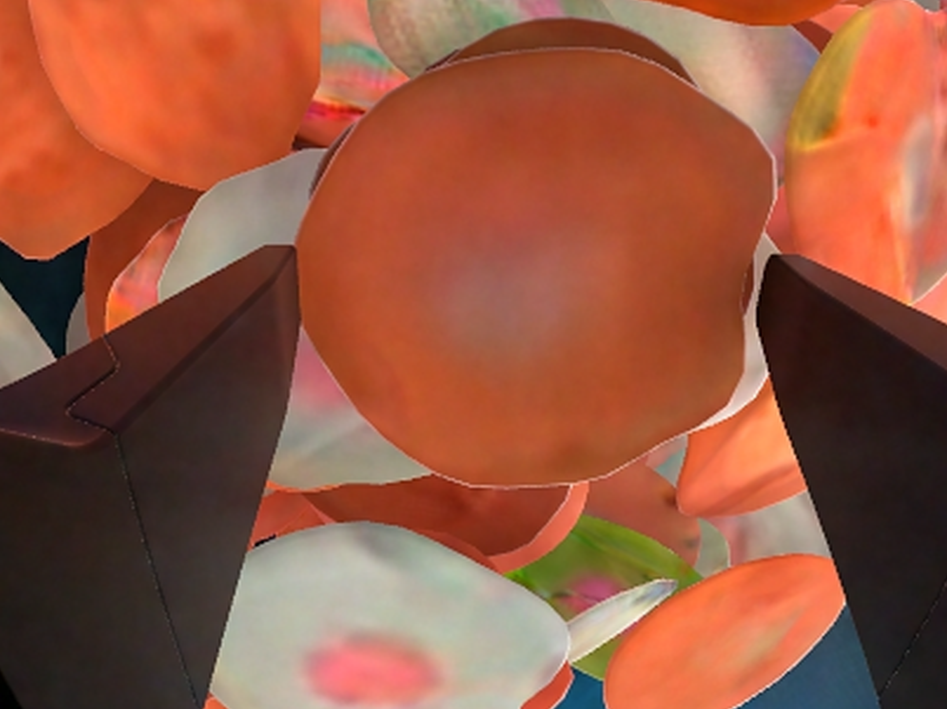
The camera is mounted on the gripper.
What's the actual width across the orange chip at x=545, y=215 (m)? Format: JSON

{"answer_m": 0.058}

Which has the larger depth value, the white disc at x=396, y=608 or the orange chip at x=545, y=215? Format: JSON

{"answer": "white disc"}

